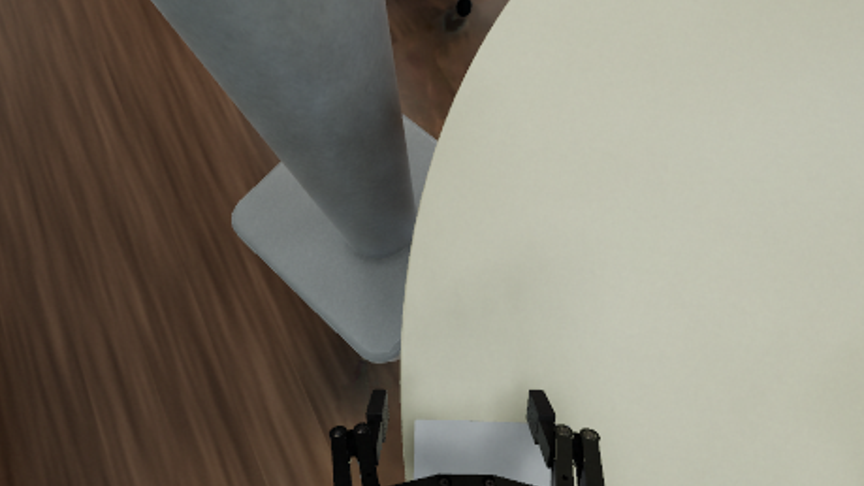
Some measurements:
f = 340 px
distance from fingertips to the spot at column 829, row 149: 29 cm
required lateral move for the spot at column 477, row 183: right
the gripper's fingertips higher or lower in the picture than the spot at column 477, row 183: lower
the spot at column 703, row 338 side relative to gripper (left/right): right
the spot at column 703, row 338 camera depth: 20 cm
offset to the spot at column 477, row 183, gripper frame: right: 2 cm, up: 10 cm and forward: 11 cm
